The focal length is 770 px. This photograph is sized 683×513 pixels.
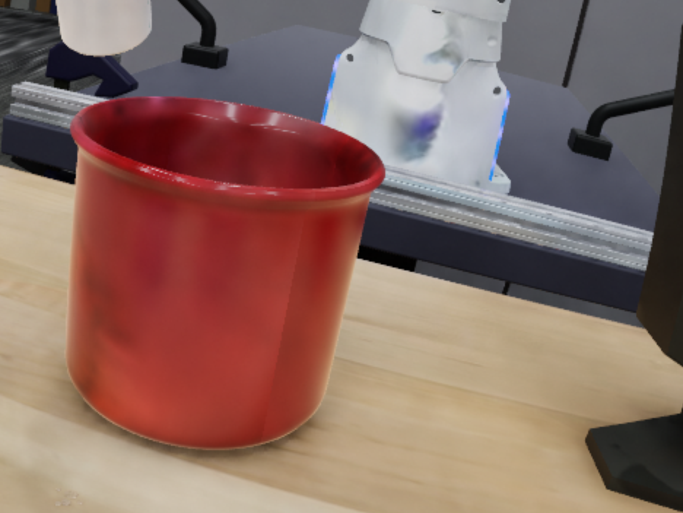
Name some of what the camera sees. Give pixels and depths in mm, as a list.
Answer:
- red mug (215, 238): 178 mm

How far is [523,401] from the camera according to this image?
0.878 feet

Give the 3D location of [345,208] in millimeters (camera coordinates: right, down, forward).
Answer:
(1, -12, 193)

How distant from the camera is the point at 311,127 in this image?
245mm

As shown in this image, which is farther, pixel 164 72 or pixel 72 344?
pixel 164 72

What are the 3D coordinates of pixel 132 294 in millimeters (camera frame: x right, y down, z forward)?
(-52, 10, 187)

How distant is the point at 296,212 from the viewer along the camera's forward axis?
7.16 inches

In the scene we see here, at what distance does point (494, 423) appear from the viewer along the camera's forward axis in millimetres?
251

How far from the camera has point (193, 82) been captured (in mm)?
857

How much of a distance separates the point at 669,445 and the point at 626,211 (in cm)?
51.2

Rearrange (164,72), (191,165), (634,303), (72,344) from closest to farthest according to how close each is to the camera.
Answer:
(72,344), (191,165), (634,303), (164,72)

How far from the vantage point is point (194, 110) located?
244 millimetres

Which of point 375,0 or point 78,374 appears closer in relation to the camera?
point 78,374

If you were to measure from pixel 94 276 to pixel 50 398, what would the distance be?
0.047 m

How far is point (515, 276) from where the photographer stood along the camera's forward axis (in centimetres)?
57.2

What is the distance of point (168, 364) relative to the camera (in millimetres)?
191

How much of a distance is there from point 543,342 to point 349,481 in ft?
0.448

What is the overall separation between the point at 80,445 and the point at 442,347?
14.8cm
